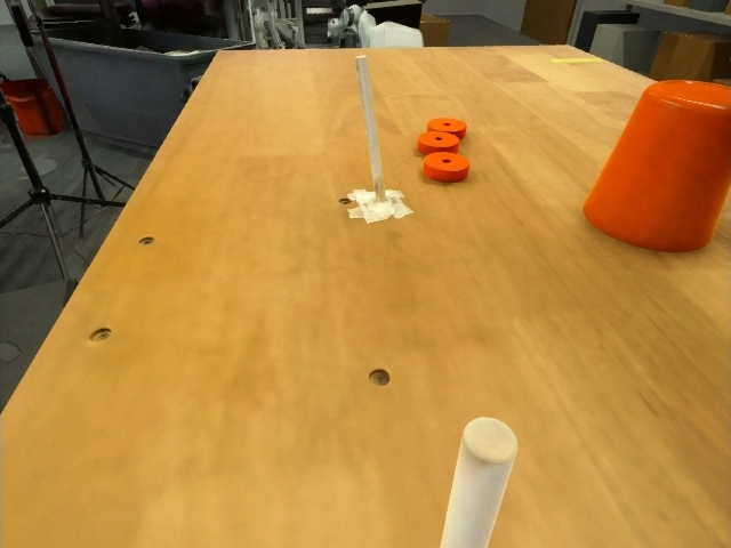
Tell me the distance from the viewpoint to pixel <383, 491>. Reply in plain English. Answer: The depth of pixel <383, 491> is 15.3 cm.
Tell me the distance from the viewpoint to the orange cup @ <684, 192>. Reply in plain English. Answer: The depth of the orange cup @ <684, 192> is 25.2 cm.
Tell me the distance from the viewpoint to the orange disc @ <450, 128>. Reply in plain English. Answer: The depth of the orange disc @ <450, 128> is 40.8 cm.
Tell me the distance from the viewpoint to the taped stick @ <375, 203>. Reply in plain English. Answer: The depth of the taped stick @ <375, 203> is 31.0 cm.
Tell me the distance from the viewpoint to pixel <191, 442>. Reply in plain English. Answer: The depth of pixel <191, 442> is 16.7 cm.
